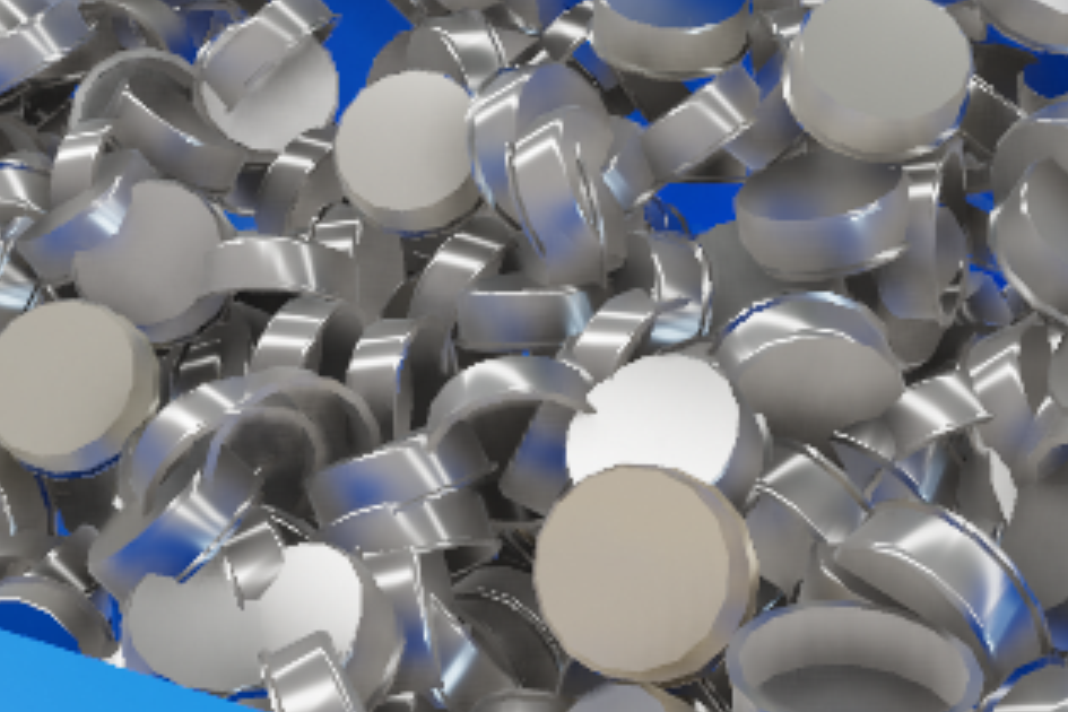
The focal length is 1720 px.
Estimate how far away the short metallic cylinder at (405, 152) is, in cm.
25.4
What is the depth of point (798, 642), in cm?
18.6
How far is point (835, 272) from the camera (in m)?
0.22
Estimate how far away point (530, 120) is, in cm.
23.9
